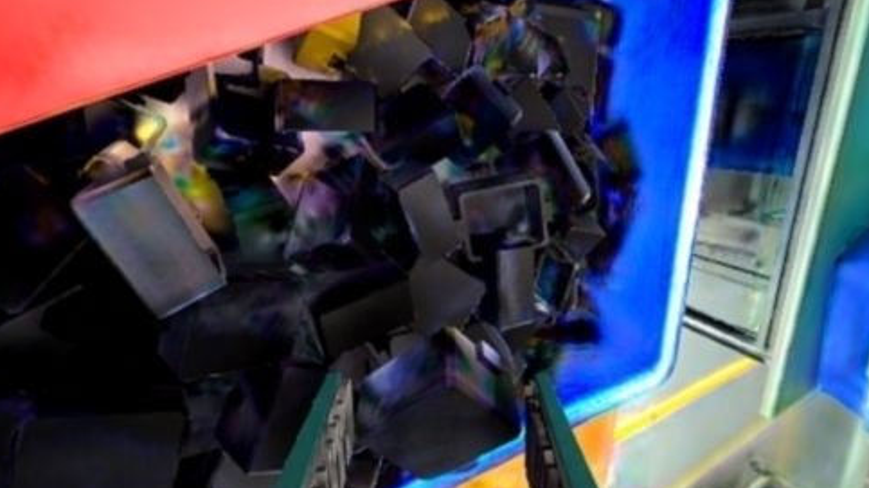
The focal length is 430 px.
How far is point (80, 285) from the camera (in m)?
0.150
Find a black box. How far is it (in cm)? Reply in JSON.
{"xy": [463, 395], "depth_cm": 11.6}
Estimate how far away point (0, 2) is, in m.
0.084
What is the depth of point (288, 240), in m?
0.168
